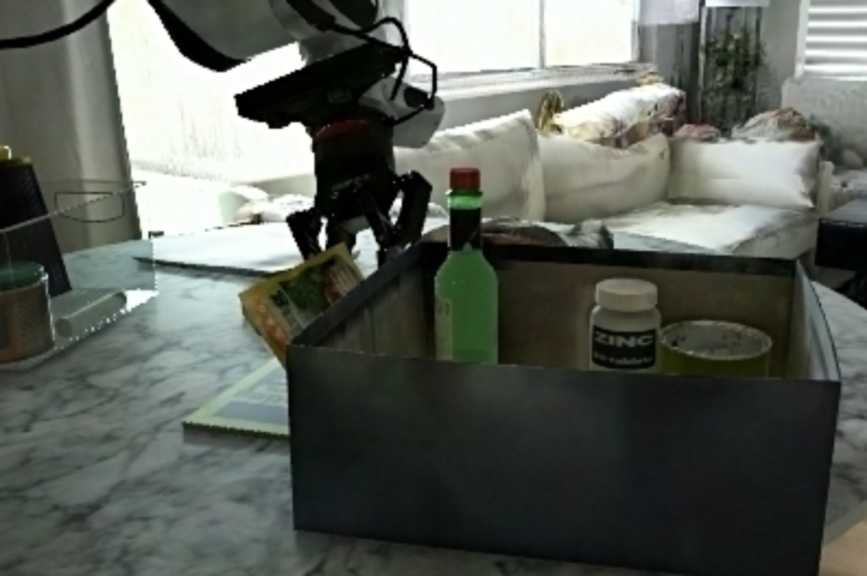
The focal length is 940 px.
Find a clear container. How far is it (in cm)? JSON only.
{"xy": [77, 258], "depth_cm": 88.9}
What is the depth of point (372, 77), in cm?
78.8
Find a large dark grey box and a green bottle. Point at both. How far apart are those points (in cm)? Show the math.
Large dark grey box: pixel (737, 461), depth ≈ 49.4 cm
Green bottle: pixel (472, 300), depth ≈ 71.4 cm
Gap in the image plane ≈ 16.8 cm
Depth gap = 71.4 − 49.4 = 22.0 cm
Total distance = √(gap in the image plane² + depth gap²) = √(16.8² + 22.0²) = 27.7 cm
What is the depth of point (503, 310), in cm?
78.6
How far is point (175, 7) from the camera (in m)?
0.80
